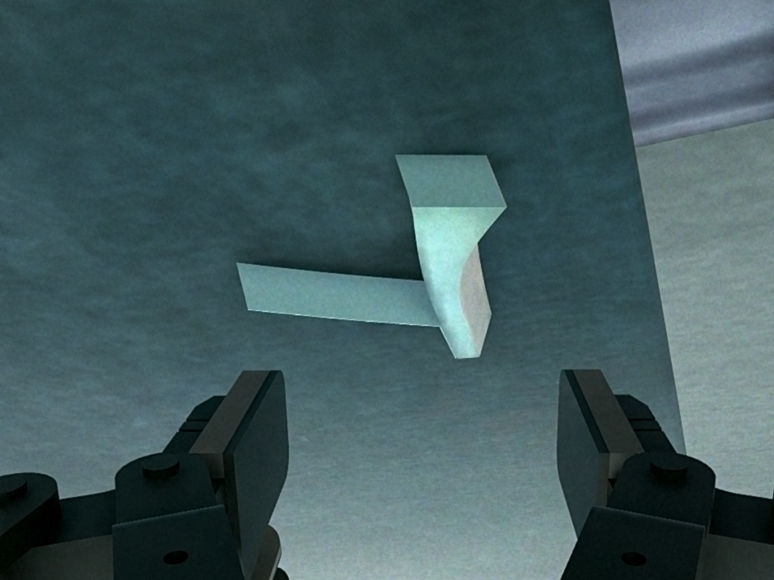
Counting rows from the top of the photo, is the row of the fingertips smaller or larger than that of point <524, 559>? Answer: Smaller.
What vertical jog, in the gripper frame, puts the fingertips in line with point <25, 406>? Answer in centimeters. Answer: Down 6.2cm.
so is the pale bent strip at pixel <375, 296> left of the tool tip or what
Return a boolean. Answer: True
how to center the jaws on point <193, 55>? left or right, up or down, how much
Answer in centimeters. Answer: Left 4.6cm / up 6.5cm.
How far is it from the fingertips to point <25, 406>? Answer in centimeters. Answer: Approx. 22.2cm.
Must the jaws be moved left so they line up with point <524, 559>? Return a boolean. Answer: False
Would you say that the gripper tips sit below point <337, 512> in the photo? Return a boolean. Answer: False.
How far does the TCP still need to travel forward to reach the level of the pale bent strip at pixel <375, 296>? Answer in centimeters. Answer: Approx. 8.3cm.
